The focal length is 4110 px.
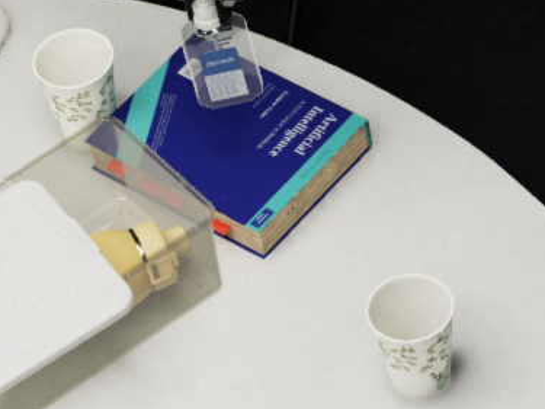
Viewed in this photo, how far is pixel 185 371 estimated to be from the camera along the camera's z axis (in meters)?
4.16

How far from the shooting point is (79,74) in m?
4.38

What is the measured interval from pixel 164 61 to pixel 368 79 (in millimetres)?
1014

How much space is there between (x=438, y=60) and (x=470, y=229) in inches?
45.84

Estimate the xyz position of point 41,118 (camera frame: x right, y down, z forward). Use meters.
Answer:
(-0.248, -0.092, 4.422)

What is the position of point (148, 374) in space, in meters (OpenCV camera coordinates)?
(-0.125, 0.172, 4.166)

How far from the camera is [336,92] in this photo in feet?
14.40

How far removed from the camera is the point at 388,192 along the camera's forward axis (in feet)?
14.06

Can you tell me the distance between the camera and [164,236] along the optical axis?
4211mm

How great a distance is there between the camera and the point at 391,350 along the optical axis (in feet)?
13.22

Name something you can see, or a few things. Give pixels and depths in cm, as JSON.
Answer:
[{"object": "transparent bottle", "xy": [231, 51], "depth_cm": 415.4}, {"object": "paper cup", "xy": [71, 50], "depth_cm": 435.6}]

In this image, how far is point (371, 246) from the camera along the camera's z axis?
4.24 m

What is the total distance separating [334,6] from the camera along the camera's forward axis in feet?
17.95
